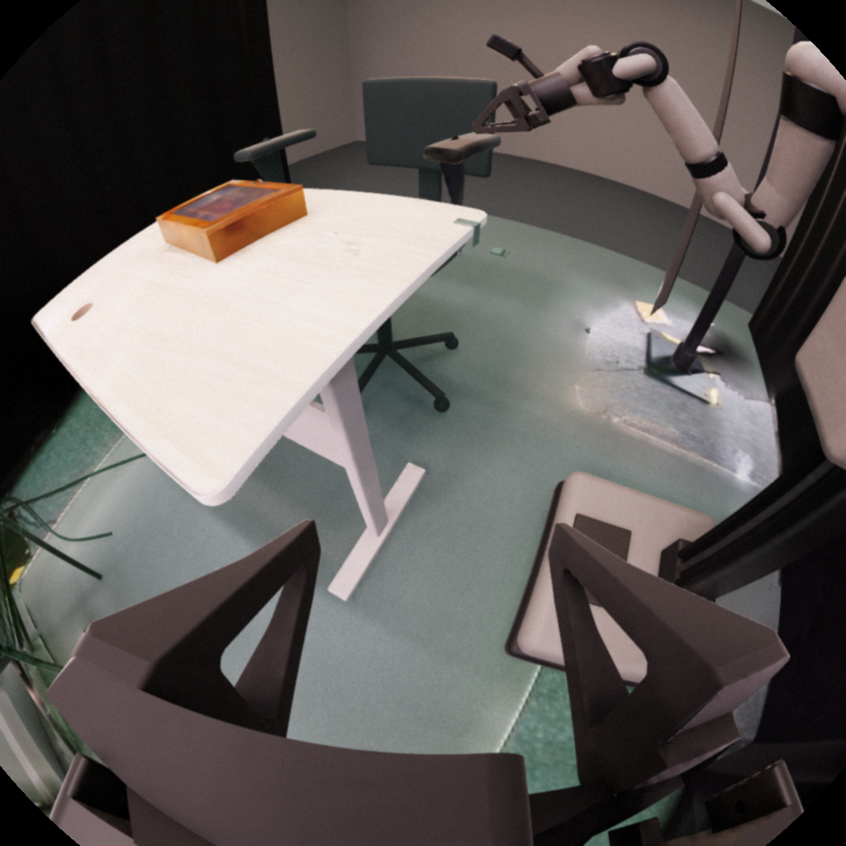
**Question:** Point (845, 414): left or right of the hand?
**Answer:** Point (845, 414)? right.

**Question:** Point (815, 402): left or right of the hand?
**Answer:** Point (815, 402)? right.

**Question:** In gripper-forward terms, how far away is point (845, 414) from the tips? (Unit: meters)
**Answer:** About 0.103 meters.

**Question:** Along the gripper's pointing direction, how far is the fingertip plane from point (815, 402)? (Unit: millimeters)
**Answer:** Roughly 157 millimeters.

